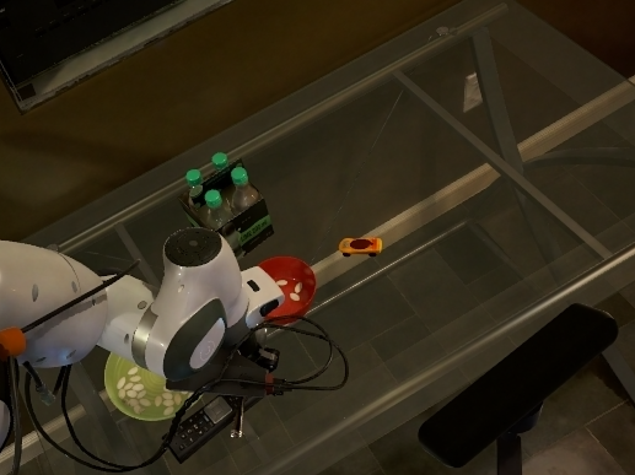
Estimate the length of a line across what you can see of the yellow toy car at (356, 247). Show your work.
Actual span ≈ 7.3 cm
Opposite edges: (338, 247), (381, 247)
Span in pixels = 381 − 338 = 43 px
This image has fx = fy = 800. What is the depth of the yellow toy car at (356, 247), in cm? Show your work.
Distance from the camera = focal length × actual span / span in pixels = 800 × 7.3 / 43 = 135.8 cm
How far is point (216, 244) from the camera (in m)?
0.938
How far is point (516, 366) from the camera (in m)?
0.604
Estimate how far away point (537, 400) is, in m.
0.594
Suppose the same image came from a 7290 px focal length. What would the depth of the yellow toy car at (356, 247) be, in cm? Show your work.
Distance from the camera = focal length × actual span / span in pixels = 7290 × 7.3 / 43 = 1237.6 cm
